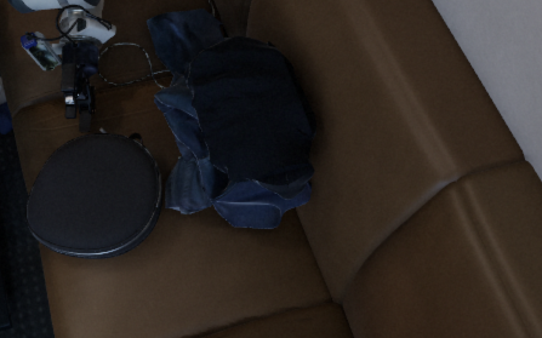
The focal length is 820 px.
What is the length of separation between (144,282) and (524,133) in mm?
696

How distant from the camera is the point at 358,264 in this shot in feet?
4.705

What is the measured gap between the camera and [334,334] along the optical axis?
1.543 meters

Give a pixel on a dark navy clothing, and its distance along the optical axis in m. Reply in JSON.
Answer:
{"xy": [230, 112], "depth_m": 1.390}

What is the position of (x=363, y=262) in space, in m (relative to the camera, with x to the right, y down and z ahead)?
(0.147, 0.151, 1.422)

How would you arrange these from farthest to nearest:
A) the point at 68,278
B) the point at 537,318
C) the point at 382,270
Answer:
the point at 68,278
the point at 382,270
the point at 537,318

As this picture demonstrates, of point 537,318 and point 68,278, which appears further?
point 68,278

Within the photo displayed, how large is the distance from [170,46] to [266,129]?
0.503 m

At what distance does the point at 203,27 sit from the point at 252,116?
0.495m

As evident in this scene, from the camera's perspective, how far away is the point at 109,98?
5.603 feet

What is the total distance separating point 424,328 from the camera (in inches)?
49.40

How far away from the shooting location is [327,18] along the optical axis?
1400mm

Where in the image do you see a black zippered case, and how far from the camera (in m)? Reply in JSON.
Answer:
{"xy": [121, 207], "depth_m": 1.464}

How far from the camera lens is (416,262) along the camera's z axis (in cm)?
126.7

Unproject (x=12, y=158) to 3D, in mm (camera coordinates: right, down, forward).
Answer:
(-692, -25, 2152)

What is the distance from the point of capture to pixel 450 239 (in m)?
1.214

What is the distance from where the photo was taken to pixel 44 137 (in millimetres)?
1659

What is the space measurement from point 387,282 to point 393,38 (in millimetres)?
378
